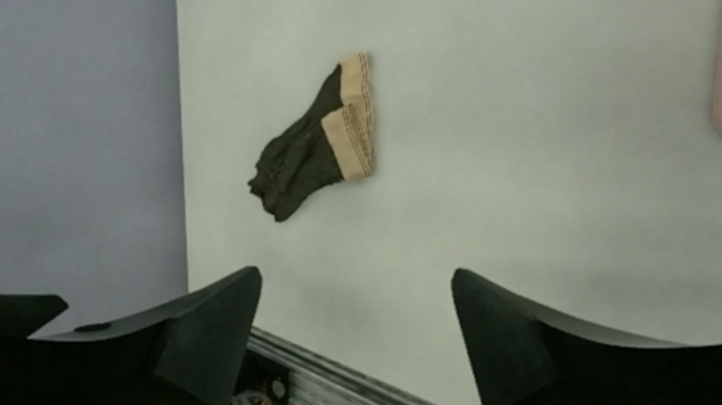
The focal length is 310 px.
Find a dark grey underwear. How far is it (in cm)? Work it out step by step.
Location: (300, 164)
Endpoints: (271, 214), (372, 99)
Size in the image = √((372 − 271)² + (214 − 99)²) = 153 px
Real size ≈ 25.1 cm
Distance from the camera = focal length × real size / size in the image = 310 × 25.1 / 153 = 50.9 cm
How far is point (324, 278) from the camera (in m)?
0.507
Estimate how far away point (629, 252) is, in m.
0.294
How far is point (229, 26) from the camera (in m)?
0.554
